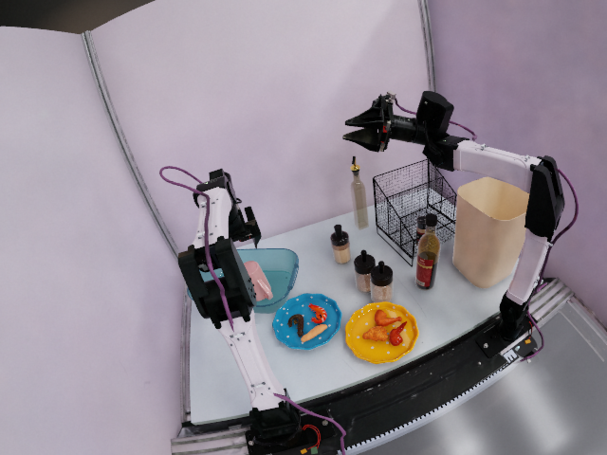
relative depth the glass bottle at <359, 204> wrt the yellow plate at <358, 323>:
28.6 centimeters.
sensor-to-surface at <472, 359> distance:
55.9 centimeters.
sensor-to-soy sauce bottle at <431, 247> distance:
68.4 centimeters.
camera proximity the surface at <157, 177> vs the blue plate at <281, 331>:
The blue plate at <281, 331>.
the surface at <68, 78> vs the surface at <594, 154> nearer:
The surface at <594, 154>.
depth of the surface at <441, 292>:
75.6 centimeters.
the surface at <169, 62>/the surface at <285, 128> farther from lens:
The surface at <285, 128>.
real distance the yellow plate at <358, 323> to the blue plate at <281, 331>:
21.6 centimeters.
